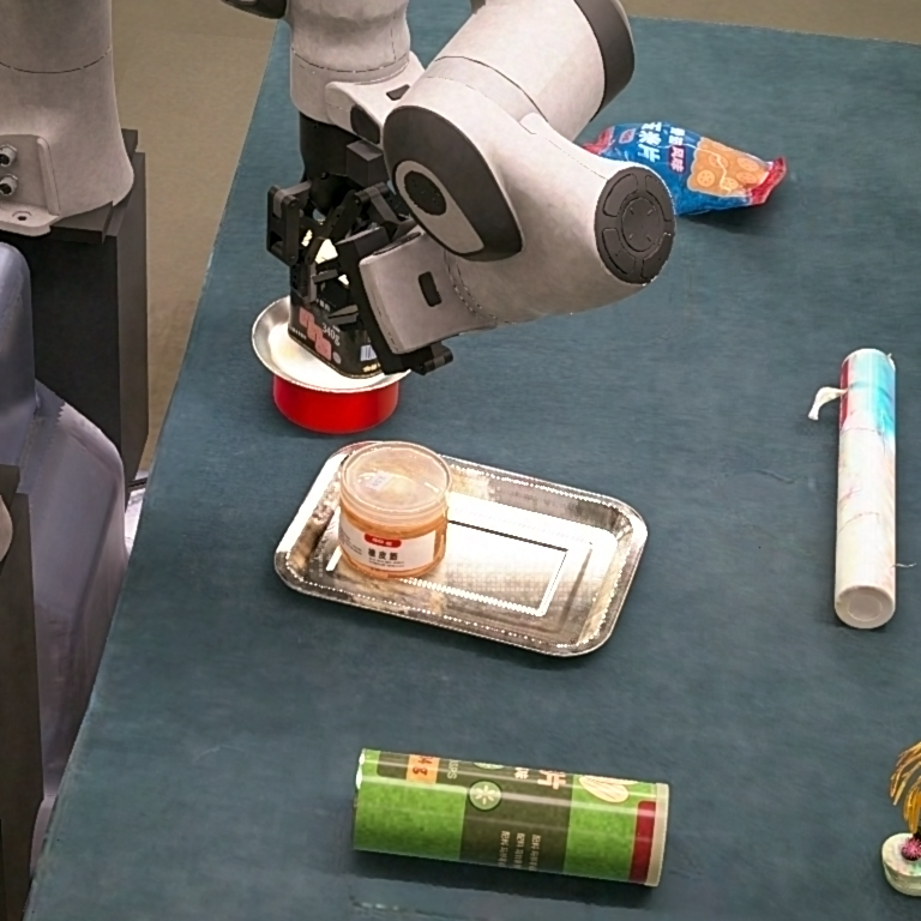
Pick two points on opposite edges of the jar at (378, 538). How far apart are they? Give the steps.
Actual size ≈ 8.2 cm
Edge pixels: (338, 537), (447, 542)
Size in pixels = sqrt((447 - 338)^2 + (542 - 537)^2) = 109 px
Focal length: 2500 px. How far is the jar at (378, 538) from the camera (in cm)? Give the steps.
Depth = focal length * actual size / size in pixels = 2500 * 8.2 / 109 = 188.1 cm
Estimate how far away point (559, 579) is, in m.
1.879
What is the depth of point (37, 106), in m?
2.141
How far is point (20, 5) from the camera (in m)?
2.079
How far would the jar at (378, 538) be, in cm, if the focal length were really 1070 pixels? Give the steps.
Depth = focal length * actual size / size in pixels = 1070 * 8.2 / 109 = 80.5 cm
